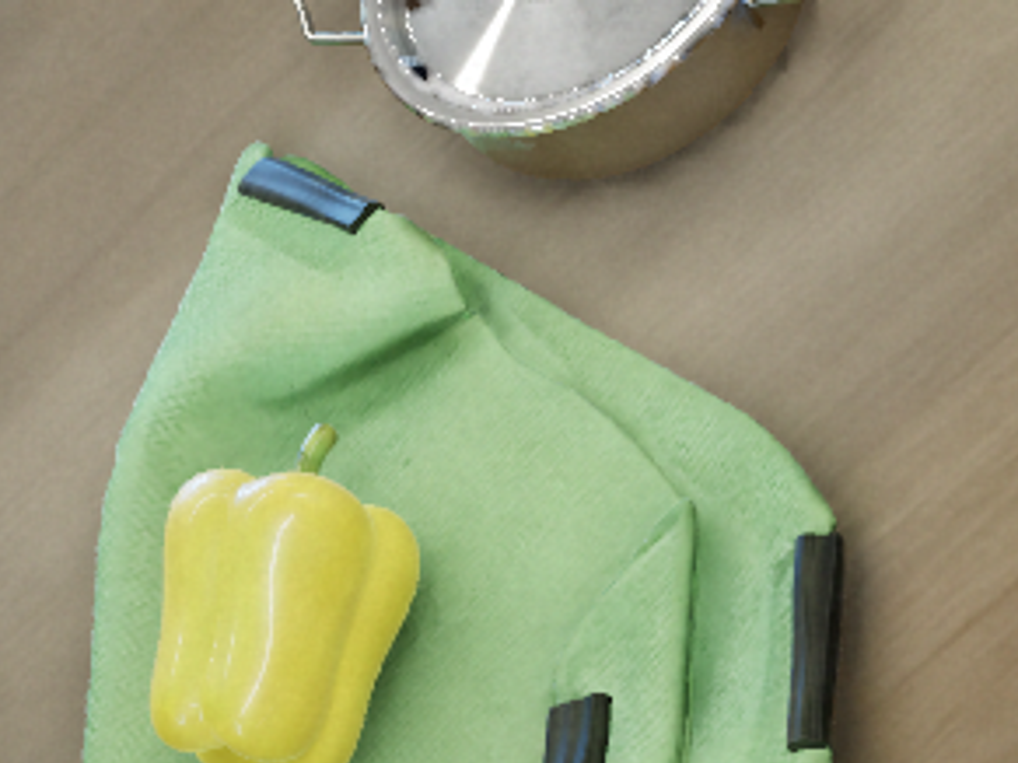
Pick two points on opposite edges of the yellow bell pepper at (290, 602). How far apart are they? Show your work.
True size ≈ 4.8 cm
Opposite edges: (164, 591), (405, 613)
Size in pixels = √((405 - 164)² + (613 - 591)²) = 242 px
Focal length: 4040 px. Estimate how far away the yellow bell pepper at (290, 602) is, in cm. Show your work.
Distance = focal length × true size / size in pixels = 4040 × 4.8 / 242 = 80.1 cm
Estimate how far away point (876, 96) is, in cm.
83.2
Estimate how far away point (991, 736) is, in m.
0.753
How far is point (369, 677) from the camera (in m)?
0.801
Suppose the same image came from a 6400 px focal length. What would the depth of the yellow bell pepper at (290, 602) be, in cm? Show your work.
Distance = focal length × true size / size in pixels = 6400 × 4.8 / 242 = 126.9 cm
